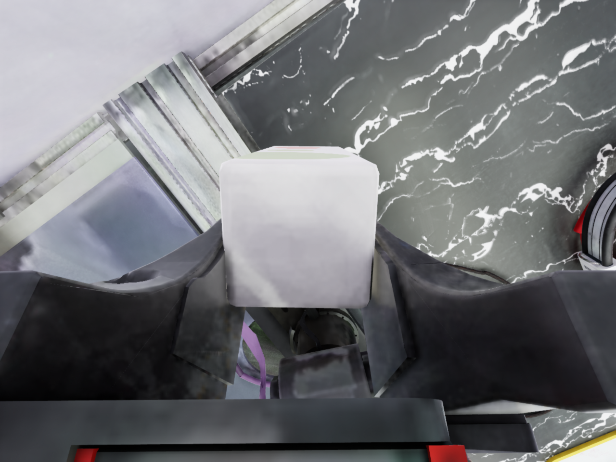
Q1. How much further away from here is the spot at pixel 402,248 than the spot at pixel 174,346? In cm, please.
A1. 3.2

Q2. distance from camera to the carton at pixel 314,214? In cm, please.
A2. 9.5

Q3. Has the spot at pixel 379,352 got more than 20 centimetres of space between it and the camera?
A3. no

Q4. Which object lies further away from the lens, the spot at pixel 154,2 or the spot at pixel 219,288?
A4. spot at pixel 154,2

Q5. What is the depth value of the spot at pixel 45,3? In cm, please.
A5. 16.3

